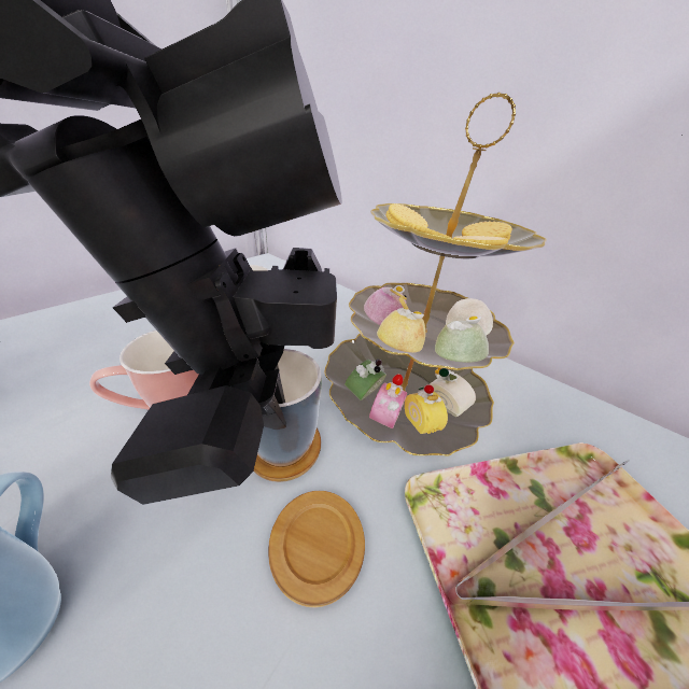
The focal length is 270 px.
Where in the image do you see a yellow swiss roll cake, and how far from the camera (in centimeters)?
[423,418], 34.0 centimeters

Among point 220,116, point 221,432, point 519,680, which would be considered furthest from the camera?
point 519,680

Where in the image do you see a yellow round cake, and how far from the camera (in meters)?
(398,333), 0.288 meters

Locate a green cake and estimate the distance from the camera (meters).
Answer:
(371, 380), 0.373 meters

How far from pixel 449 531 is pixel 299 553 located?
152 mm

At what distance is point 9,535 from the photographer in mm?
171

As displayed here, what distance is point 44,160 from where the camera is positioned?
100mm

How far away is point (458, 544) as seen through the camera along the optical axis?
0.265m

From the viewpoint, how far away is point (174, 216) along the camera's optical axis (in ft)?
0.408

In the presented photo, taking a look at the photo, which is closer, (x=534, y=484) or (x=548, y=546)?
(x=548, y=546)

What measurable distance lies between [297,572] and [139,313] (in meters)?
0.246

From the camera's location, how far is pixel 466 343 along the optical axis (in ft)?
0.910

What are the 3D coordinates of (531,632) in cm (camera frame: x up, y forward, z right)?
(-23.9, 22.0, 15.5)

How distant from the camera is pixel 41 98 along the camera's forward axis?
104 mm

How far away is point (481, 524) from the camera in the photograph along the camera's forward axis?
0.922 feet

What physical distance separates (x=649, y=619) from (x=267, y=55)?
0.473 m

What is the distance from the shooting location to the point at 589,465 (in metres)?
0.352

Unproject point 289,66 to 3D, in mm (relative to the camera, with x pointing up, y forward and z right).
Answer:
(91, 86, -18)

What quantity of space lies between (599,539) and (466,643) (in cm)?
18.8

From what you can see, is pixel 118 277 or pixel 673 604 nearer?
pixel 118 277

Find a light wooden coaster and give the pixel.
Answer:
(327, 533)
